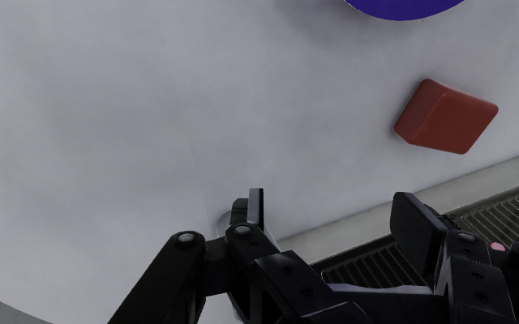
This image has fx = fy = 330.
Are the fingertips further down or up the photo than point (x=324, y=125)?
down
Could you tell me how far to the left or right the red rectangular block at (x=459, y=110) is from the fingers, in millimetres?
right by 170 mm
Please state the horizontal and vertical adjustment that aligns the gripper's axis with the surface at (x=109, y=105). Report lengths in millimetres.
left by 145 mm and up by 33 mm
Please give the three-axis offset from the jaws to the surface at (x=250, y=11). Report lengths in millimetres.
left by 37 mm, up by 100 mm and forward by 120 mm
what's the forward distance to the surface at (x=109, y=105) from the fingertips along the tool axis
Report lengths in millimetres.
106 mm
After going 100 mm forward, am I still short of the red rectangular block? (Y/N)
Y
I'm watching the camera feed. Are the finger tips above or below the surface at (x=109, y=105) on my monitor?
below
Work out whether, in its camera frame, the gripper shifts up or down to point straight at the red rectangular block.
up
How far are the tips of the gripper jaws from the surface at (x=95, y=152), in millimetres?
199 mm
